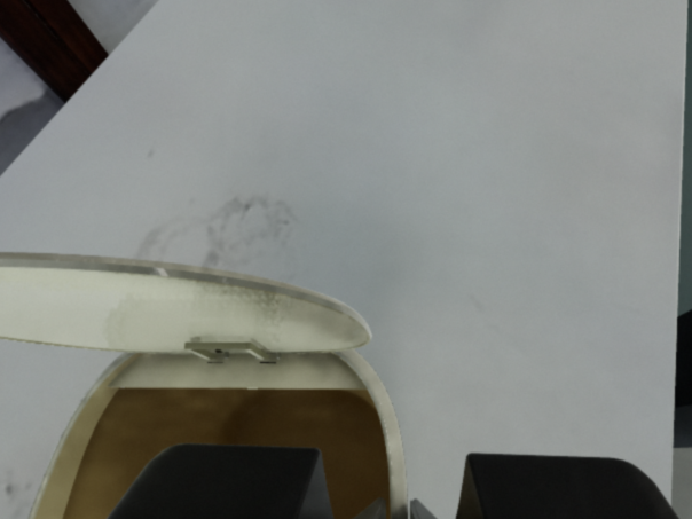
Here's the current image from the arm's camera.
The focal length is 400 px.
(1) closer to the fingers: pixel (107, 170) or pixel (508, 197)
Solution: pixel (508, 197)
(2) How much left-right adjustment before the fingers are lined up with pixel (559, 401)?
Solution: right 4.3 in
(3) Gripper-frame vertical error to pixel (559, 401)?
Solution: down 2.1 in
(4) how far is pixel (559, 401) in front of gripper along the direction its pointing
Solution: approximately 5.1 in
